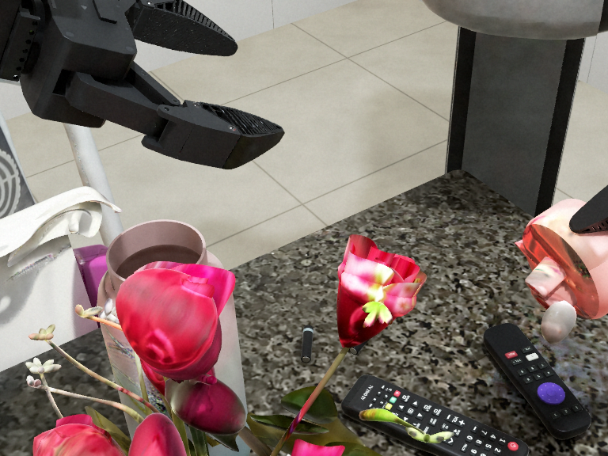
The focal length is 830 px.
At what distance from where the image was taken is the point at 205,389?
15.33 inches

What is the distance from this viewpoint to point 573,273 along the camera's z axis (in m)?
0.56

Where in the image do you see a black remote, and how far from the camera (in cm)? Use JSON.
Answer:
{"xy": [565, 411], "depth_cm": 74.5}

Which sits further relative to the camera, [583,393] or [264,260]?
[264,260]

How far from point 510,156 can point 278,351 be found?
44.5cm

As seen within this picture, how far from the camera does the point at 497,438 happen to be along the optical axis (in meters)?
0.73

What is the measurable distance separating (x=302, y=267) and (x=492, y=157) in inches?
12.86

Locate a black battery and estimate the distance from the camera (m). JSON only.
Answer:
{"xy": [309, 339], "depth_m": 0.840}

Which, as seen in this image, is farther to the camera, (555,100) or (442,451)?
(555,100)

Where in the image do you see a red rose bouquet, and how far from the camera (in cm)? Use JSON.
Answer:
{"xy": [179, 355], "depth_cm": 35.0}

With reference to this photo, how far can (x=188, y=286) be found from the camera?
35.3 centimetres

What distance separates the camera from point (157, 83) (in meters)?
0.47

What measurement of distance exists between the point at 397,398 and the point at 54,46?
46.7 centimetres

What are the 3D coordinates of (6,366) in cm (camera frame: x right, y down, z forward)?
(-31.7, 14.8, 87.1)

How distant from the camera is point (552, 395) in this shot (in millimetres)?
759

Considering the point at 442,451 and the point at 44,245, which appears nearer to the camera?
the point at 442,451

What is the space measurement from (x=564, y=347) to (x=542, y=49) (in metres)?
0.36

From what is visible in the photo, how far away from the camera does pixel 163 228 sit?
0.62 metres

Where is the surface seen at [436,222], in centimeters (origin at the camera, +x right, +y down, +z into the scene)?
(15.8, -0.6, 99.2)

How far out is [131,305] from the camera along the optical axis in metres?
0.35
